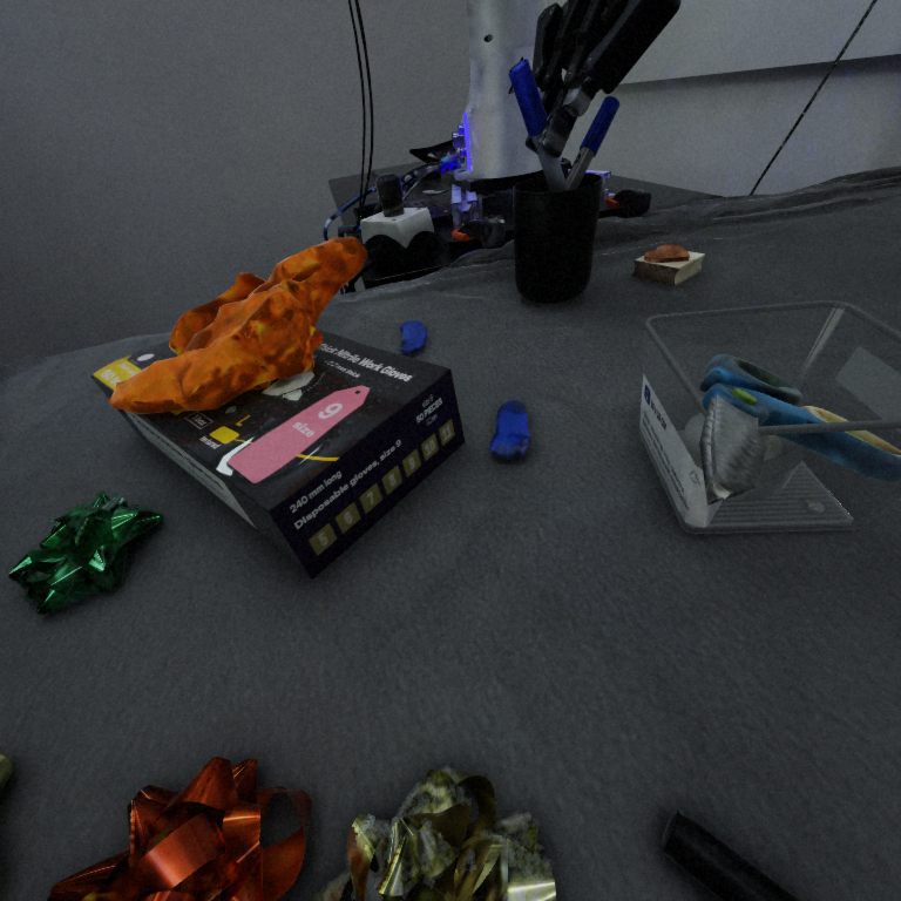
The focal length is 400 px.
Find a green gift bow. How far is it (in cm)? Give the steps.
Pixel: (61, 570)
Endpoints: (54, 525), (120, 582)
Apparent size = √((120 - 54)² + (582 - 525)²) = 87 px
Actual size ≈ 4.7 cm
Distance from the camera = focal length · actual size / apparent size = 400 · 4.7 / 87 = 21.6 cm
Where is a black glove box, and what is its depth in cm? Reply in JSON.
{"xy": [334, 479], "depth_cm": 20.0}
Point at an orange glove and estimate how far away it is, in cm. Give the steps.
Pixel: (203, 339)
Endpoints: (223, 293), (262, 387)
Apparent size = √((262 - 223)² + (387 - 293)²) = 102 px
Actual size ≈ 6.7 cm
Distance from the camera = focal length · actual size / apparent size = 400 · 6.7 / 102 = 26.3 cm
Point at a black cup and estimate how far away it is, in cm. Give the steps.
Pixel: (540, 256)
Endpoints: (557, 191), (557, 303)
Apparent size = 303 - 191 = 112 px
Actual size ≈ 10.1 cm
Distance from the camera = focal length · actual size / apparent size = 400 · 10.1 / 112 = 36.1 cm
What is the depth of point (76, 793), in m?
0.155
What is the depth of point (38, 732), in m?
0.173
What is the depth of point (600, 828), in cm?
13.0
